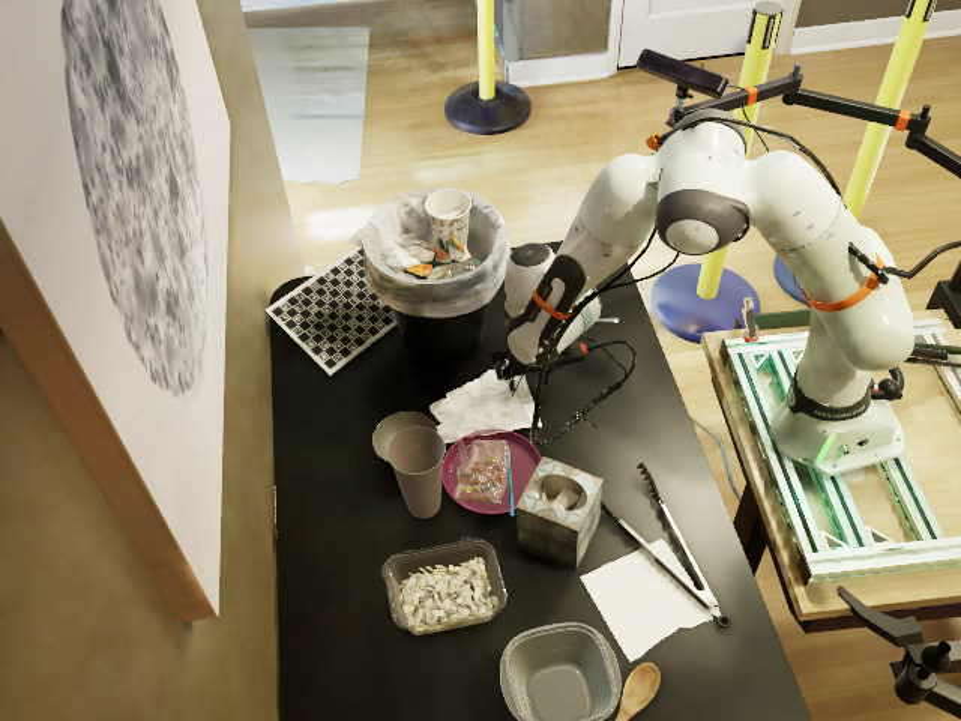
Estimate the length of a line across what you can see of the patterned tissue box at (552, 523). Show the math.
Real span ≈ 16.8 cm
Edges: (540, 555), (576, 468)
Span in the image = √((576 - 540)² + (555 - 468)²) = 94 px
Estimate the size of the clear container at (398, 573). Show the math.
Real span ≈ 18.7 cm
Edges: (389, 599), (501, 574)
Span in the image = √((501 - 389)² + (599 - 574)²) = 115 px
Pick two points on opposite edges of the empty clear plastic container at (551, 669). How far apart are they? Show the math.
Real span ≈ 18.0 cm
Edges: (500, 671), (620, 671)
Span in the image = 620 - 500 = 120 px
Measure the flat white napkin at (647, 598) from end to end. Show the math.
Real span ≈ 15.2 cm
Edges: (624, 557), (668, 635)
Span in the image = √((668 - 624)² + (635 - 557)²) = 90 px
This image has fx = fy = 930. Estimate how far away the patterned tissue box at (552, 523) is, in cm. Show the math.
Distance from the camera = focal length × real span / span in the image = 930 × 16.8 / 94 = 166.2 cm
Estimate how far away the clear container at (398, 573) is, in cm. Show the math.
Distance from the camera = focal length × real span / span in the image = 930 × 18.7 / 115 = 151.2 cm
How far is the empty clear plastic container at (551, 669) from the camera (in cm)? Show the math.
Distance from the camera = focal length × real span / span in the image = 930 × 18.0 / 120 = 139.5 cm
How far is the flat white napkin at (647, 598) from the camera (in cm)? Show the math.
Distance from the camera = focal length × real span / span in the image = 930 × 15.2 / 90 = 157.1 cm
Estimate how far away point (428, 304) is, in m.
1.709
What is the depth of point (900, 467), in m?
1.608
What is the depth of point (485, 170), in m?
3.503
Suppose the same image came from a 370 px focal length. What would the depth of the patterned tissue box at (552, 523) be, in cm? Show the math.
Distance from the camera = focal length × real span / span in the image = 370 × 16.8 / 94 = 66.1 cm
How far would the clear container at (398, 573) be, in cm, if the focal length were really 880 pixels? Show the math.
Distance from the camera = focal length × real span / span in the image = 880 × 18.7 / 115 = 143.1 cm
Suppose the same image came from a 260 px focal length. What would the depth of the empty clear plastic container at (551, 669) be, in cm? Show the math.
Distance from the camera = focal length × real span / span in the image = 260 × 18.0 / 120 = 39.0 cm
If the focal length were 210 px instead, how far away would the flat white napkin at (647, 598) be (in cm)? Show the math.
Distance from the camera = focal length × real span / span in the image = 210 × 15.2 / 90 = 35.5 cm
